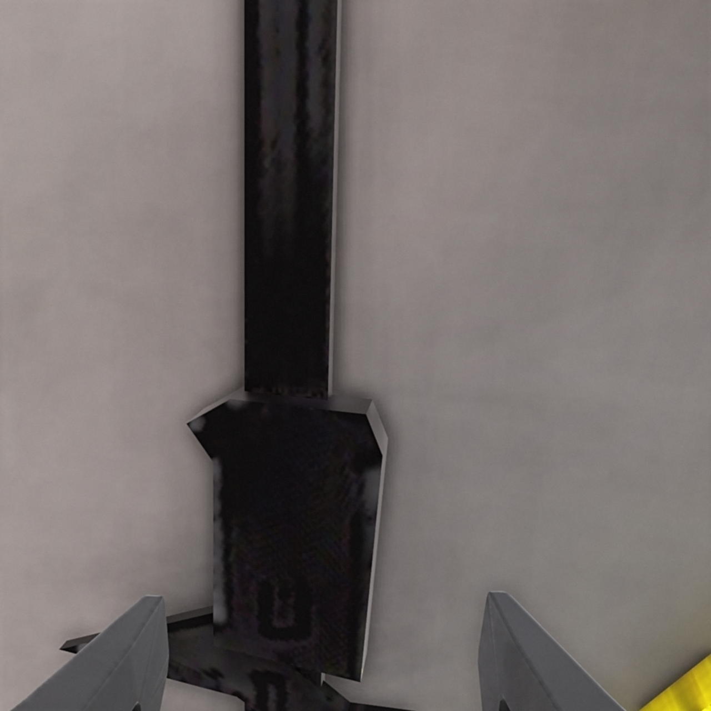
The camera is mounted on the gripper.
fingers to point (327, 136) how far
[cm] Point (327, 136) is 7.8 centimeters away.
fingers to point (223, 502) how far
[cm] Point (223, 502) is 3.0 centimeters away.
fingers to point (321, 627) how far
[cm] Point (321, 627) is 2.3 centimeters away.
